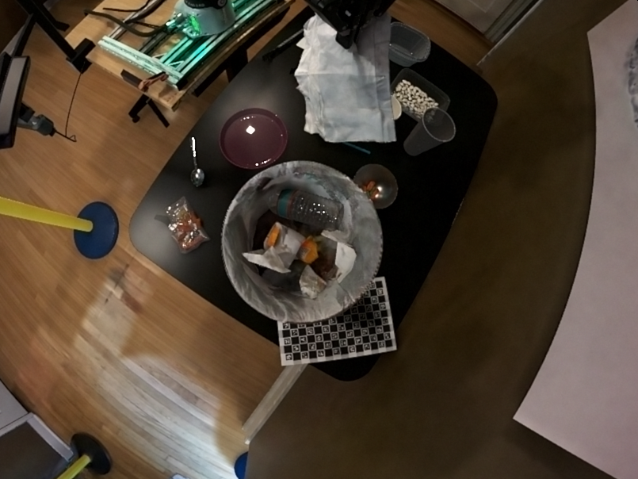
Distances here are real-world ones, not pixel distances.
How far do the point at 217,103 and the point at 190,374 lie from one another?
4.350 ft

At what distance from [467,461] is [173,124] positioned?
1847mm

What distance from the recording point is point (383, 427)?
535 mm

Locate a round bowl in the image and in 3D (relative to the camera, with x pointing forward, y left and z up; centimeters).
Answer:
(387, 195), at (78.9, -19.0, 12.0)

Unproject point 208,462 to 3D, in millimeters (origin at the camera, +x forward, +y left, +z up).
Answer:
(1300, 625, -1325)

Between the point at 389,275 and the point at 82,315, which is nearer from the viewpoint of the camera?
the point at 389,275

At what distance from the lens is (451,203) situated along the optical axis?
2.775ft

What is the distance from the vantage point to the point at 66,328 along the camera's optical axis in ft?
4.089

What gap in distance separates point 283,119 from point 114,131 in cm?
132.4

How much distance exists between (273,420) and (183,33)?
159.9cm

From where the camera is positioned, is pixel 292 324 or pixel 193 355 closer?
pixel 292 324

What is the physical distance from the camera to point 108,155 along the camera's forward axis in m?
1.386

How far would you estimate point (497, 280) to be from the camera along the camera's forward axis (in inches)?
20.23

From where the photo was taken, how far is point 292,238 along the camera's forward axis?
56.5 cm

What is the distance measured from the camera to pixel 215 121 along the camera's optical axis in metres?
0.766

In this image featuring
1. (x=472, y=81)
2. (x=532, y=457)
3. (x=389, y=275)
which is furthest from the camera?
(x=472, y=81)

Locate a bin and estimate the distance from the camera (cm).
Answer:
[367, 217], 51.6 cm

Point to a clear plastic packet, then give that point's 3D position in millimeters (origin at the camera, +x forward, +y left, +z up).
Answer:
(191, 235), at (707, 327, 11)

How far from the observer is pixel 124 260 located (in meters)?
1.353

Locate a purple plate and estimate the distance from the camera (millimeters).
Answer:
[263, 131], 778 millimeters

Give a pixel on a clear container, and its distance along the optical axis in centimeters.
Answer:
(436, 97), 83.3 centimeters

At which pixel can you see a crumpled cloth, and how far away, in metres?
[328,82], 0.360 metres

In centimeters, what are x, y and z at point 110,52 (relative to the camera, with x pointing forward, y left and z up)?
(67.8, 68.5, 65.1)
